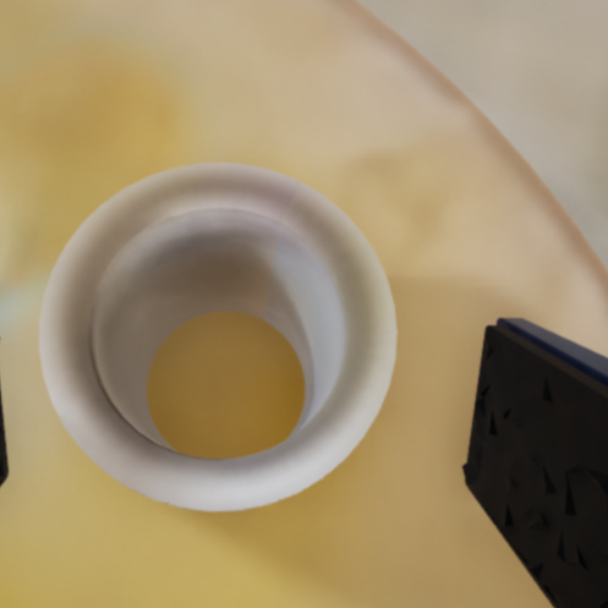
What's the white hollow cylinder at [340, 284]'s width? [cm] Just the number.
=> 4.2
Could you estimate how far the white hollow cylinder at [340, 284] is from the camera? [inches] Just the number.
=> 2.9
